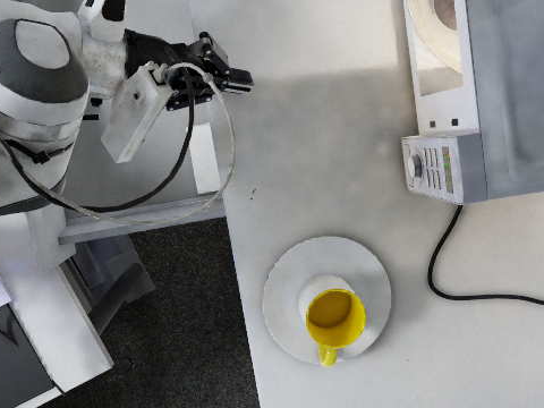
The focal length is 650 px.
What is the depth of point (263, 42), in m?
0.916
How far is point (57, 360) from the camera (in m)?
1.043
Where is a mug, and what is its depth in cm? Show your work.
Position in the image: (342, 326)
Opposite edges: (307, 328), (363, 305)
Size in the image = sqrt((363 - 307)^2 + (328 - 305)^2) = 61 px
Actual size: about 8.5 cm
Depth = focal length * actual size / size in the image = 650 * 8.5 / 61 = 90.6 cm
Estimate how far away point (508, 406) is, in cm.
103.2
